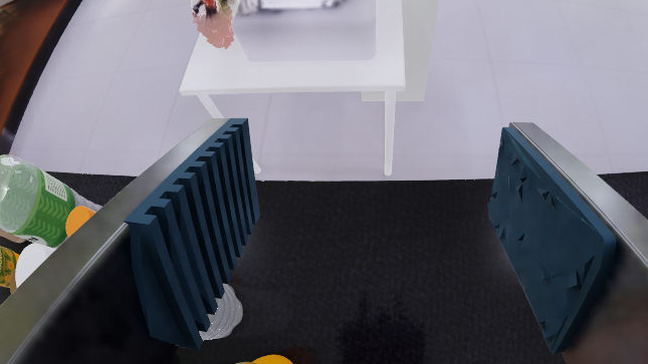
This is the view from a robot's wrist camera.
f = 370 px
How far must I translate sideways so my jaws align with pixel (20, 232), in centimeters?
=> left: 27.8cm
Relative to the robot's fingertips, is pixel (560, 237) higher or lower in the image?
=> lower
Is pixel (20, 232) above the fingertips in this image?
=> no
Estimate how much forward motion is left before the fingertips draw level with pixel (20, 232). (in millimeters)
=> 79mm
